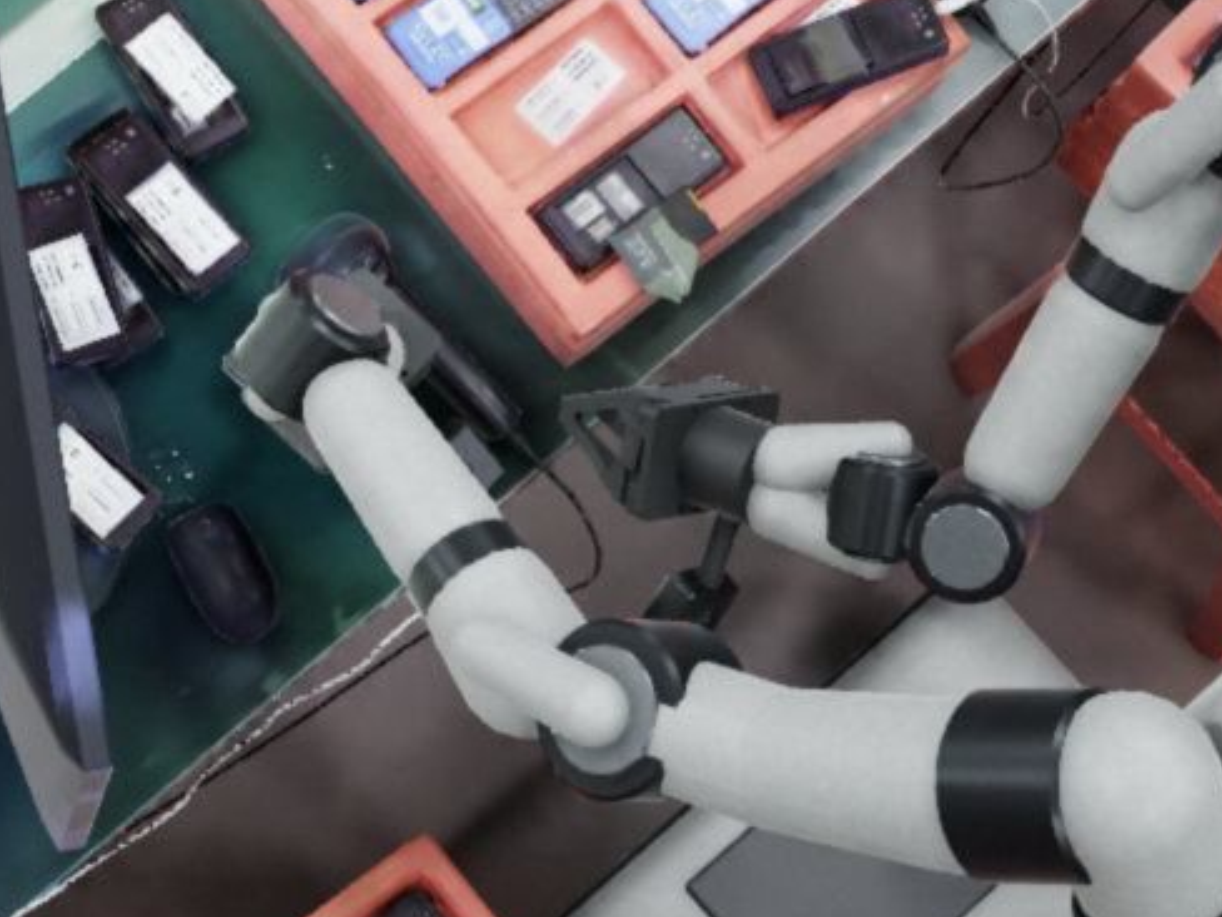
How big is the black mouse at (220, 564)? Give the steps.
Real size ~ 8.4 cm
Endpoints: (193, 508), (257, 637)
Size in the image = sqrt((257 - 193)**2 + (637 - 508)**2) = 144 px
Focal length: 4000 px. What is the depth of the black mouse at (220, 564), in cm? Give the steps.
Depth = focal length * real size / size in the image = 4000 * 8.4 / 144 = 233.3 cm
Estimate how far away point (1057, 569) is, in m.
3.18
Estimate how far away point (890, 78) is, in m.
2.37
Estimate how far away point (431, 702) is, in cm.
312.0
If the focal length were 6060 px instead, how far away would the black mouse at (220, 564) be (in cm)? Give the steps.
Depth = focal length * real size / size in the image = 6060 * 8.4 / 144 = 353.5 cm
